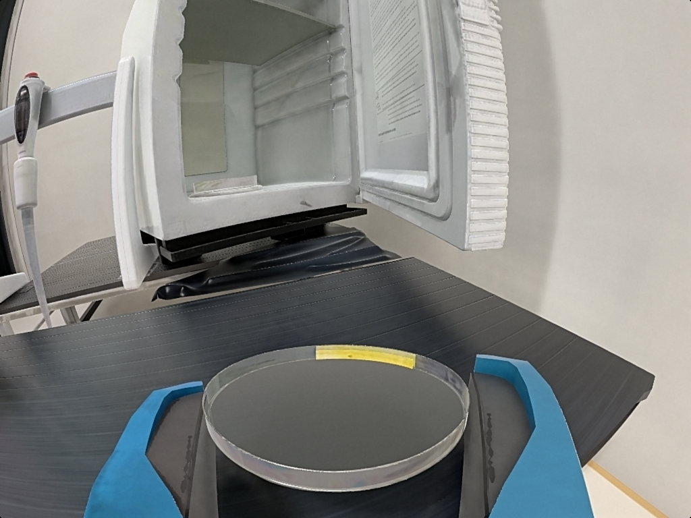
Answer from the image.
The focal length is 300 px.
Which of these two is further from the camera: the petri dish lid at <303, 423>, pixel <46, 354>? pixel <46, 354>
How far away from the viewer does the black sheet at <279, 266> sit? approx. 11.6 in
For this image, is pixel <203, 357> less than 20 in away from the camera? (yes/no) yes
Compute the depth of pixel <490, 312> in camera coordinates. approx. 7.7 in
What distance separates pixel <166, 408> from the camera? approx. 2.9 in
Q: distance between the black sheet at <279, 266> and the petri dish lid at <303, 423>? approx. 8.8 in
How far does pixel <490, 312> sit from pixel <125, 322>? approx. 11.6 in
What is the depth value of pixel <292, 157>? approx. 21.3 in
